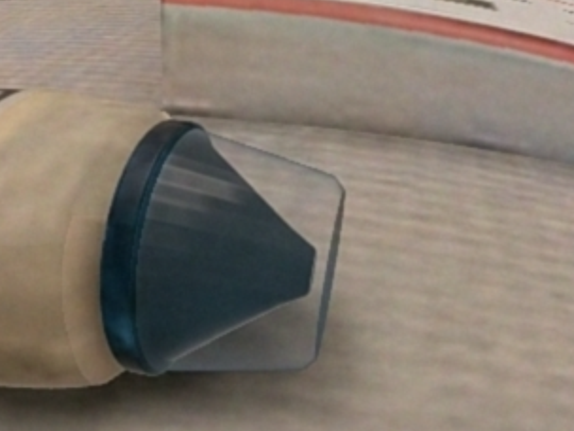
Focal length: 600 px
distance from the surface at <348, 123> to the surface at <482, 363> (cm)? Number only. 10.7
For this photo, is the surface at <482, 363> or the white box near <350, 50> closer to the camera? surface at <482, 363>
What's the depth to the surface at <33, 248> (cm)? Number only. 8.1
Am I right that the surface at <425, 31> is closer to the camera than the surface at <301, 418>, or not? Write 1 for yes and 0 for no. 0
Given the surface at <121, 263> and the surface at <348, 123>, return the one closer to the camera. surface at <121, 263>
